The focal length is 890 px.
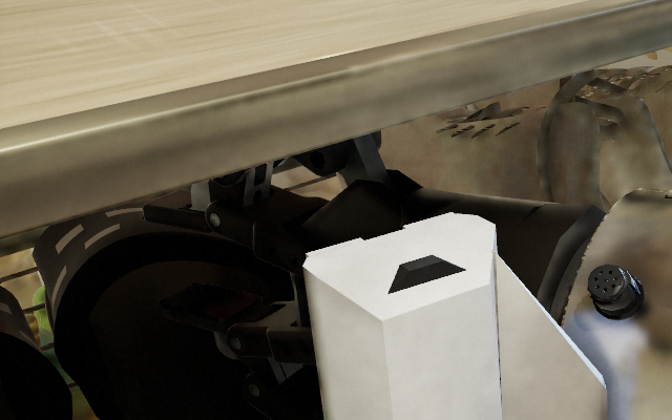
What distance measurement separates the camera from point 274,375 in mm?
327

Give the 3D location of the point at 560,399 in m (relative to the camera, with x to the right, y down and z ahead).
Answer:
(0.047, 0.040, 0.188)

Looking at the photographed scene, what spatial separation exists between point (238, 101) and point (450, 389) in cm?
7.0

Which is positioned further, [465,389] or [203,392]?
[203,392]

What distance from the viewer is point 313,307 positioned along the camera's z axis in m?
0.168

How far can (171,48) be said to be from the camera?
199mm

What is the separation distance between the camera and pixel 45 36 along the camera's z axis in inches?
7.92

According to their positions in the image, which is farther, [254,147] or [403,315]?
[254,147]

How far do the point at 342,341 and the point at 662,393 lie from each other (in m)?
0.076

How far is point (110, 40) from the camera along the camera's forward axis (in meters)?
0.201

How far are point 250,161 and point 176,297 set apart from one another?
179 millimetres

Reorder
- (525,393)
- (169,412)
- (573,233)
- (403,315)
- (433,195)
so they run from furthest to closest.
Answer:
(169,412)
(433,195)
(573,233)
(525,393)
(403,315)

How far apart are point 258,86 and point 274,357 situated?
0.483 ft

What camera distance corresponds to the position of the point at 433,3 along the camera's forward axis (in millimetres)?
241

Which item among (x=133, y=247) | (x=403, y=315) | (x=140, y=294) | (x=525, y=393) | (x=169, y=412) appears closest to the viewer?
(x=403, y=315)

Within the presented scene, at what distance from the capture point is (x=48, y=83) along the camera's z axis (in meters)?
0.178

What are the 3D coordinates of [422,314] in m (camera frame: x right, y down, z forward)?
(0.016, 0.019, 0.164)

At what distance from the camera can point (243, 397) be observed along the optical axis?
384 mm

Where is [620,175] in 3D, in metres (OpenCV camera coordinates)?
(0.150, -0.018, 0.472)

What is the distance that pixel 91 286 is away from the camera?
34.5cm

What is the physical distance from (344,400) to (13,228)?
6.9 centimetres

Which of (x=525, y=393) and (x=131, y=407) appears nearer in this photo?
(x=525, y=393)

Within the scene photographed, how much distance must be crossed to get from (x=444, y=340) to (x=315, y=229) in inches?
4.80
